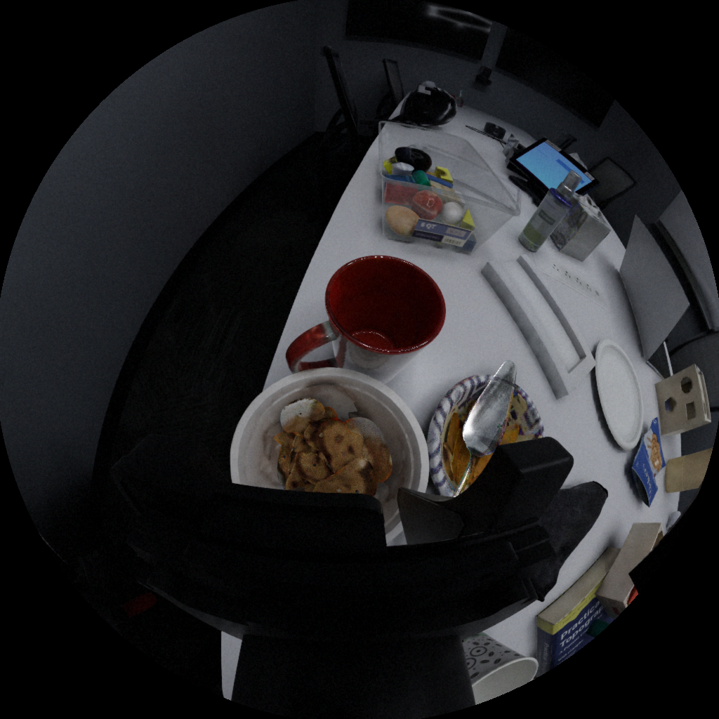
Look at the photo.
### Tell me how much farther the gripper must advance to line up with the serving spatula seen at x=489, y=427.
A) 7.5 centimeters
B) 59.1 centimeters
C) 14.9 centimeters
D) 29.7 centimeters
A)

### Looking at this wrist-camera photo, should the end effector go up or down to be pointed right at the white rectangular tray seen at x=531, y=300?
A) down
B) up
B)

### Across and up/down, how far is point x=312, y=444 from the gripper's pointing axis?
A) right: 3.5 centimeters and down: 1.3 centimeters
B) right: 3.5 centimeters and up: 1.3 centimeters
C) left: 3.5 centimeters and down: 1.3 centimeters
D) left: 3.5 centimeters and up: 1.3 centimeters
C)

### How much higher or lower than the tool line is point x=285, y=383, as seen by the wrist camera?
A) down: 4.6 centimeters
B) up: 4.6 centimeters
B)

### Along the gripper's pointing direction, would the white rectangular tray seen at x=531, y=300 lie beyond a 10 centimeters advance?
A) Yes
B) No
A)

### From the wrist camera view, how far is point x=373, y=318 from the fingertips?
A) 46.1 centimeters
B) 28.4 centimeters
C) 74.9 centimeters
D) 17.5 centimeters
D)

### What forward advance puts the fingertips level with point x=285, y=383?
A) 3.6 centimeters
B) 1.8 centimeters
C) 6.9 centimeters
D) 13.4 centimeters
C)

